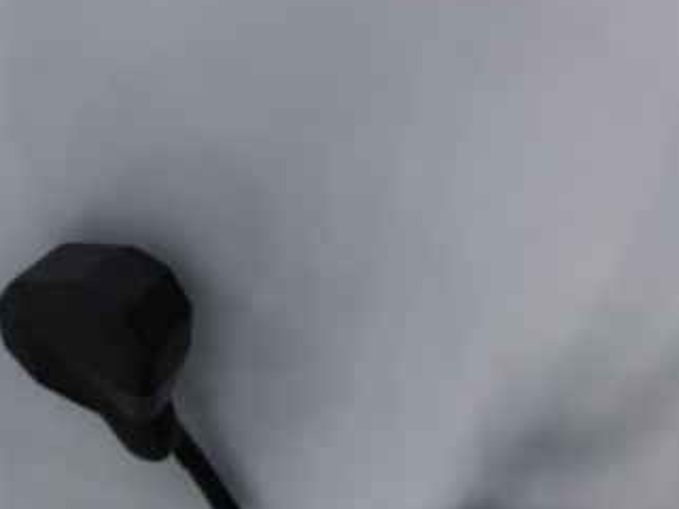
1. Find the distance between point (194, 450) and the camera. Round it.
~5 inches
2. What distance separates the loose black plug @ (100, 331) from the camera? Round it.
~4 inches
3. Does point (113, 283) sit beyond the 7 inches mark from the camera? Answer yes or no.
No
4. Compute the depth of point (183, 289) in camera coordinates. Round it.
~5 inches
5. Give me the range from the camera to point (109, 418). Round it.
~5 inches
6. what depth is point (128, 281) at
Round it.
~4 inches
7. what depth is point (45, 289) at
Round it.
~4 inches
